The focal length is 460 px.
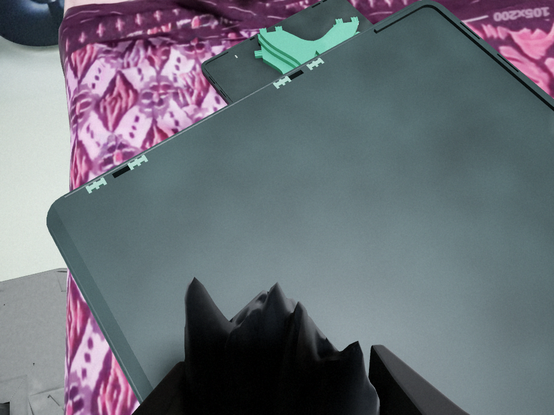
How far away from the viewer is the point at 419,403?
7.8 cm

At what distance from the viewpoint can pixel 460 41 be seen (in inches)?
9.08

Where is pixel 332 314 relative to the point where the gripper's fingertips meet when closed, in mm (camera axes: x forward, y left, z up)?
(62, -20, 0)

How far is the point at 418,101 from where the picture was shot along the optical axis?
0.215m

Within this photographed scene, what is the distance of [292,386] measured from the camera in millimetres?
84

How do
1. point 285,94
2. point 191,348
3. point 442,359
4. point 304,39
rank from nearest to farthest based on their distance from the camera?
point 191,348
point 442,359
point 285,94
point 304,39

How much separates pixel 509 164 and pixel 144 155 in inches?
6.35

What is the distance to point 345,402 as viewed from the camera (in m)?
0.090

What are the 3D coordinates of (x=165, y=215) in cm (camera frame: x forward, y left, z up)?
(19.0, 4.7, -0.4)

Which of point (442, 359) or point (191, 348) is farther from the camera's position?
point (442, 359)

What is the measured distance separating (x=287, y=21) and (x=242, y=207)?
47.9 cm

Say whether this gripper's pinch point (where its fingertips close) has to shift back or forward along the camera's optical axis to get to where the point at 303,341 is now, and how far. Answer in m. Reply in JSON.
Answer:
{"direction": "back", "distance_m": 0.029}

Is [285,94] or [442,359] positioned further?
[285,94]

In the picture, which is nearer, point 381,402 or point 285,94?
point 381,402

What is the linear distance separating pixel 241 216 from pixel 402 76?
10.6cm

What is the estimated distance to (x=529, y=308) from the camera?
174 millimetres

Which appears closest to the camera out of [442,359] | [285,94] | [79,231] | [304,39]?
[442,359]

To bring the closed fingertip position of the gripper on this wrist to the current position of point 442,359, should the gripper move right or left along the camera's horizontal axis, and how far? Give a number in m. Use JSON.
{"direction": "right", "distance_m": 0.059}

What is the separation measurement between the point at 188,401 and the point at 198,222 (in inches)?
3.80

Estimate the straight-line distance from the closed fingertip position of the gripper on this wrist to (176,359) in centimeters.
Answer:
6.8

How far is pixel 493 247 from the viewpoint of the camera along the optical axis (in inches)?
7.25

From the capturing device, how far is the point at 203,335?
0.080 metres

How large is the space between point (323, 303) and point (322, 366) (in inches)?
3.52

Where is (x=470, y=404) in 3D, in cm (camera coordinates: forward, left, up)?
(16.0, -6.8, -6.9)

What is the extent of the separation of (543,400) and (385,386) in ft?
0.331

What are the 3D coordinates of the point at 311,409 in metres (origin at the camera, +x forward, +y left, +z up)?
(0.085, -0.006, -0.038)

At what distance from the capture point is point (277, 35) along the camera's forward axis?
1.864 feet
